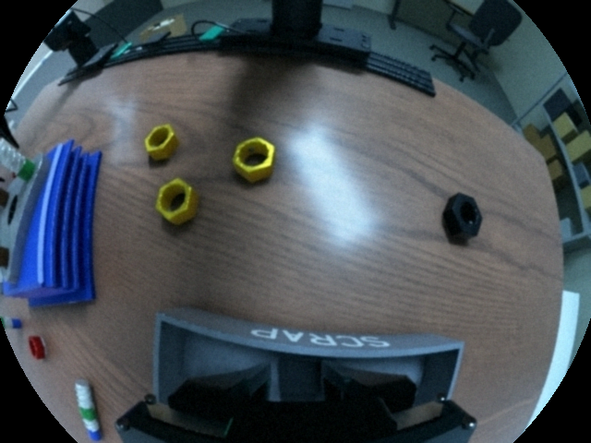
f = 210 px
Question: Which side of the fingers is the hexagonal nut at (256, 147) on, and how far over?
Answer: Something like 32 millimetres to the left.

Question: Which side of the fingers is the nut at (464, 229) on, and how far over?
Answer: Something like 143 millimetres to the right.

Question: Which side of the fingers is pixel (509, 135) on, and how far over?
Answer: Something like 364 millimetres to the right.

Question: Which side of the fingers is pixel (273, 50) on, and how far over?
Answer: Something like 29 millimetres to the left.

